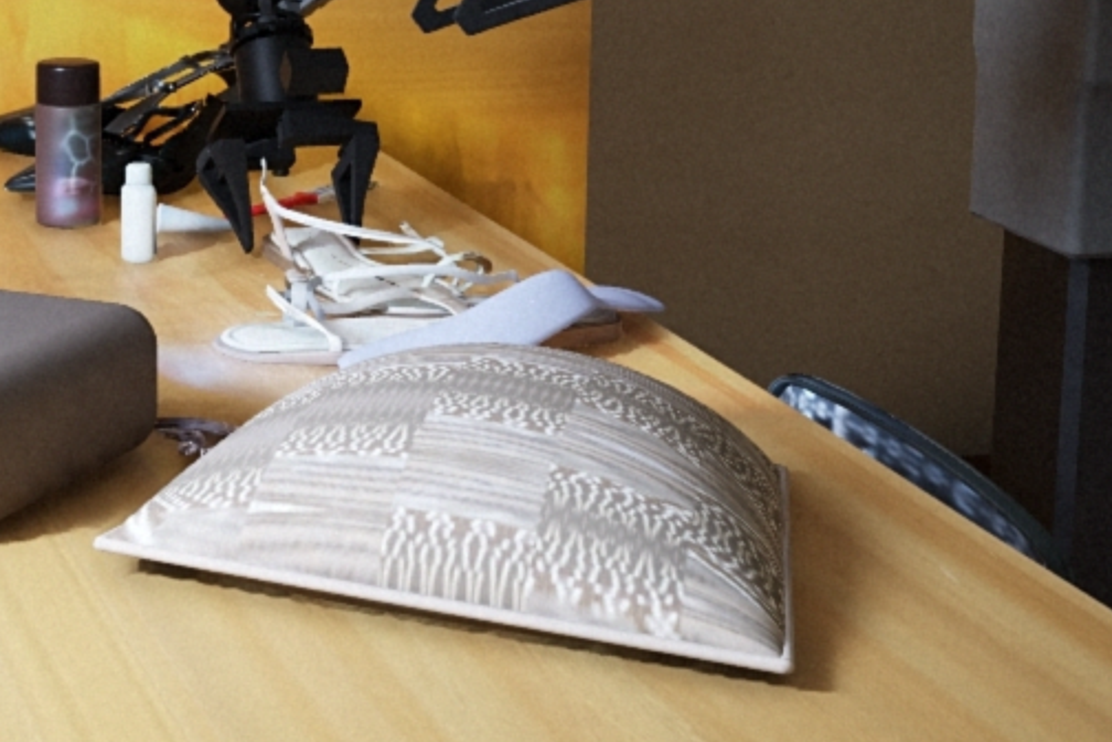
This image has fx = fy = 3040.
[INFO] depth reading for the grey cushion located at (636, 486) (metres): 1.40
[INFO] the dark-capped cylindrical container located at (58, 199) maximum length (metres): 0.09
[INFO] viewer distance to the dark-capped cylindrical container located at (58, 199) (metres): 2.25
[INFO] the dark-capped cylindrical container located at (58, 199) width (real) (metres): 0.05
